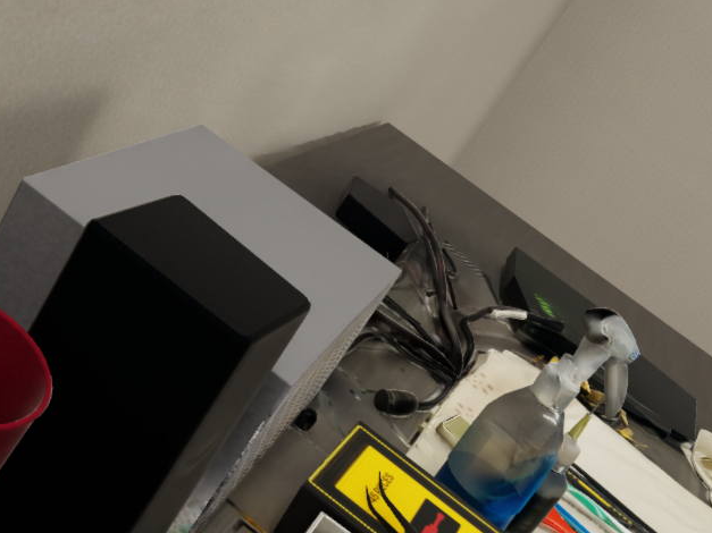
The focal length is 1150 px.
Find the depth of the clear spray bottle near (x=511, y=460). Report lengths in inches. Leave out the unit. Answer: 26.8
the depth at the surface at (x=309, y=74) in inches? Leave out the unit. Answer: 44.1
distance camera the black cables near (x=403, y=338)
Report lengths in inches. Leave out the unit. Answer: 35.6
Okay, how far behind the surface at (x=228, y=326) does the surface at (x=178, y=61) sit in inches? Leave out the unit. Answer: 15.3
Give an estimate of the distance between the small black box near (x=361, y=210) and the surface at (x=309, y=74). Report lengths in inches. Leave out the unit. Answer: 5.7
Say how far the clear spray bottle near (x=511, y=460) is from the black cables near (x=403, y=338). Report lengths in inches. Leave out the unit. Answer: 9.3
closer to camera: the small black box near (x=361, y=210) or the black upright block near (x=86, y=474)? Answer: black upright block
What's the depth to the surface at (x=576, y=277) in inches? Leave out the unit. Answer: 55.7
